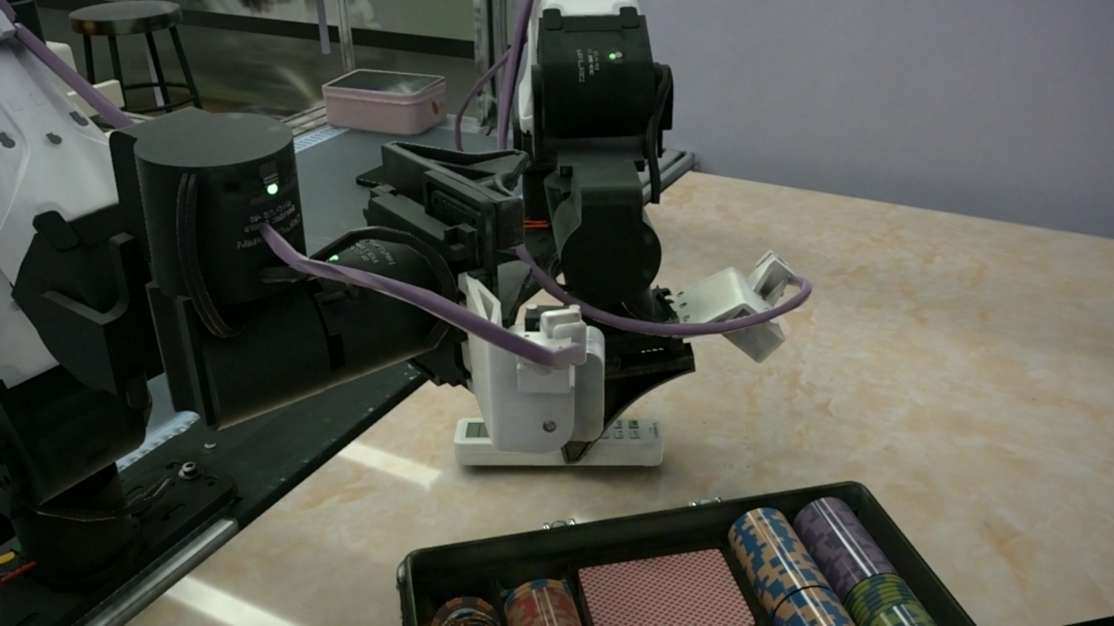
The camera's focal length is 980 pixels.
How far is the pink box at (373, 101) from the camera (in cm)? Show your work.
Actual span ≈ 17.6 cm
Endpoints: (323, 97), (446, 107)
Span in pixels = sqrt((446 - 323)^2 + (107 - 97)^2) = 123 px
Depth = focal length * actual span / span in pixels = 980 * 17.6 / 123 = 140.2 cm
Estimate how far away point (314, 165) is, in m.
1.286
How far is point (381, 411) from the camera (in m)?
0.784
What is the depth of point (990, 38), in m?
1.082
